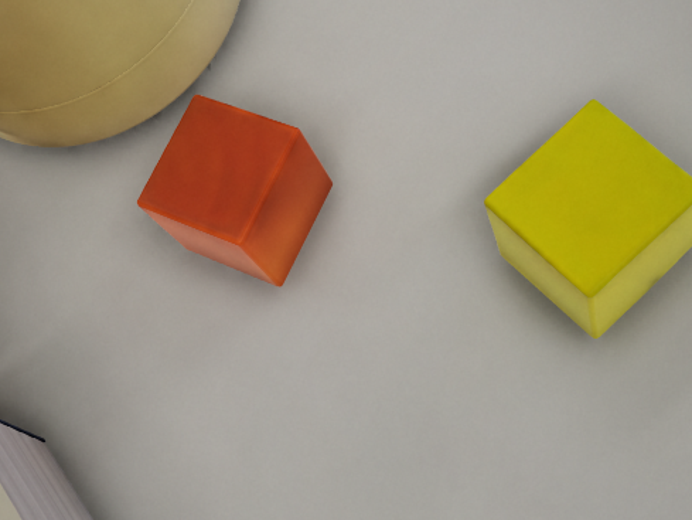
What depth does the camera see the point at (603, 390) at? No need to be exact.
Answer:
9 inches.
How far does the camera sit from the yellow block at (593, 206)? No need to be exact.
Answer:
8 inches.
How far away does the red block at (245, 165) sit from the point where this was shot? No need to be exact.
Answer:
9 inches.
